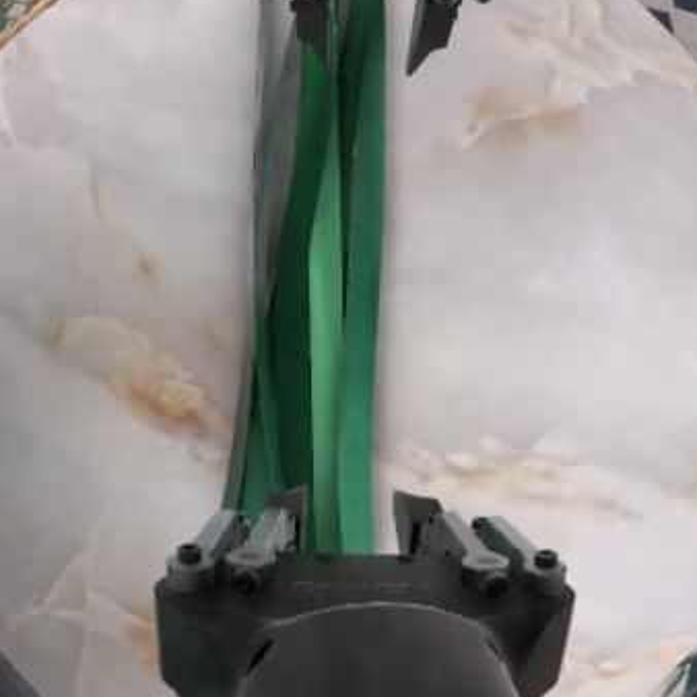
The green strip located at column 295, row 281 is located 110 millimeters from the end effector's fingertips.
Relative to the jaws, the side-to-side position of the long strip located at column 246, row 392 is 49 millimeters to the left.
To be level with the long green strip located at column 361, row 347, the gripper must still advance 54 millimeters.
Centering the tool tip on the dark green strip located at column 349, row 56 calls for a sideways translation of 3 millimeters to the right.
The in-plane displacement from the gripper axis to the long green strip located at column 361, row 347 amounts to 8 millimeters to the right and 58 millimeters up.
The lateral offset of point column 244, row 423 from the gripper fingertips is 50 millimeters to the left.
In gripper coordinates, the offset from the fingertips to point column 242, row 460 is 51 millimeters to the left, 2 millimeters up and 45 millimeters forward.
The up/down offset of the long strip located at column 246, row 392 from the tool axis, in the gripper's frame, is 36 millimeters up.
